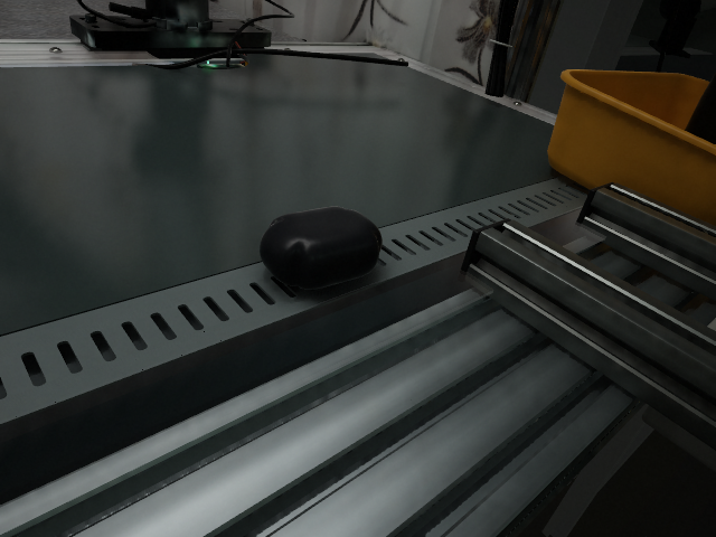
Prompt: Any idea how far the surface at 702,283 is from the surface at 700,116 (inches)?
Response: 7.4

Prompt: Please tell me the depth of the surface at 227,435 as seen from the camera. Report lengths in inches.
Response: 7.0

Prompt: The surface at 50,270 or the surface at 448,207, which one's closer?
Response: surface at 50,270

Prompt: Camera-to-surface at 305,165 range (inches)?
Response: 13.6

Prompt: Give me the range from the camera to the surface at 294,64. Report lengths in inches.
Response: 22.7

Prompt: Estimate the real-world distance between the surface at 305,165 and the surface at 448,207. Report lengths in inches.
Response: 3.9

Prompt: How far is the surface at 702,283 from where the picture was taken (inches)?
Response: 11.6

